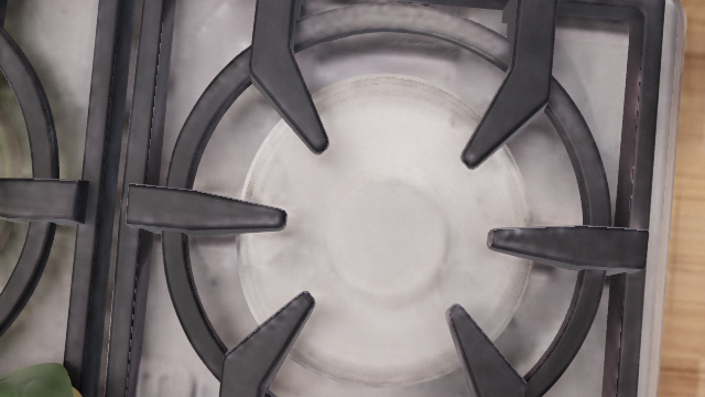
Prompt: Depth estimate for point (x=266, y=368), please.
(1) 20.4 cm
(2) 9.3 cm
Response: 1

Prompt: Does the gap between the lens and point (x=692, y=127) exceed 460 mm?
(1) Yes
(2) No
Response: 2

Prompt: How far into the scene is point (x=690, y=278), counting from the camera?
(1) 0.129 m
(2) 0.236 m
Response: 2

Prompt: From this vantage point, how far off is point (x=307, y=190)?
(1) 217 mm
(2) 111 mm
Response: 1

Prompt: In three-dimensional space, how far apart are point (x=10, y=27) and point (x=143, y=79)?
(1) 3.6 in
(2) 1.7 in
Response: 2

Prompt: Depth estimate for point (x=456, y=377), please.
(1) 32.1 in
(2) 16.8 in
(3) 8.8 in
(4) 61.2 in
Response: 3

